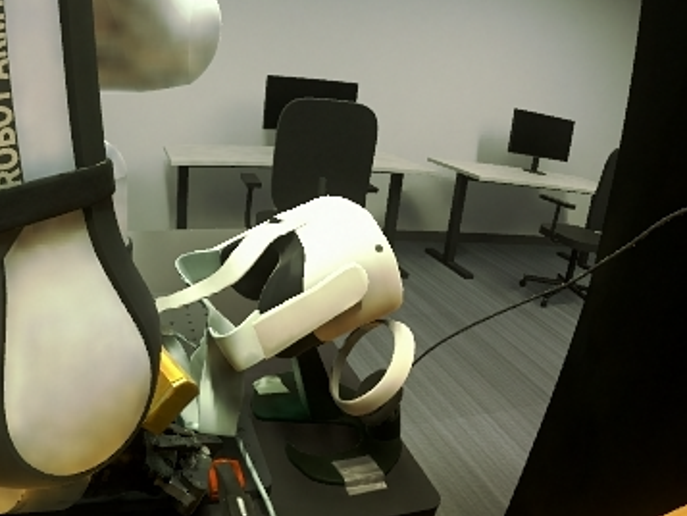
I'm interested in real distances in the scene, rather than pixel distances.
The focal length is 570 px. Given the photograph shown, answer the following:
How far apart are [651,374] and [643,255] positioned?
0.535 feet

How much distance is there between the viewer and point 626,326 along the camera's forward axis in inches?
28.31

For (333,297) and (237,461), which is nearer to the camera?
(333,297)

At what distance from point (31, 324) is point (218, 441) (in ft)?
1.114

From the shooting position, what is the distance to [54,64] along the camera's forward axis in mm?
151

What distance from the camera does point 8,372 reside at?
15.3 cm

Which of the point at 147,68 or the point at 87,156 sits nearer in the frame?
the point at 87,156

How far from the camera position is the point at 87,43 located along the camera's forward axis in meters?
0.160

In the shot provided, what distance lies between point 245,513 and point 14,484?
23.0 centimetres

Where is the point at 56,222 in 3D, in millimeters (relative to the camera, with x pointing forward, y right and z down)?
(162, -89, -13)

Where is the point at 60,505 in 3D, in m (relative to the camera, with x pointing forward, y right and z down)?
(0.286, -0.171, 0.144)

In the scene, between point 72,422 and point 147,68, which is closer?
point 72,422

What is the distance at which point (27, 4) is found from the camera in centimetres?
13.9

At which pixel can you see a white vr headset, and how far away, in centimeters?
(310,253), 44.6 centimeters

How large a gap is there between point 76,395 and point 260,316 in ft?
0.783

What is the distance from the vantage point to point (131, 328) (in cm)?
19.1

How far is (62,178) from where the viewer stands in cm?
15.7

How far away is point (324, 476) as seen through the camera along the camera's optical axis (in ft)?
1.566

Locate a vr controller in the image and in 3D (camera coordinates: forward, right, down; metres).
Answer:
(378, 395), at (0.453, 0.029, 0.112)
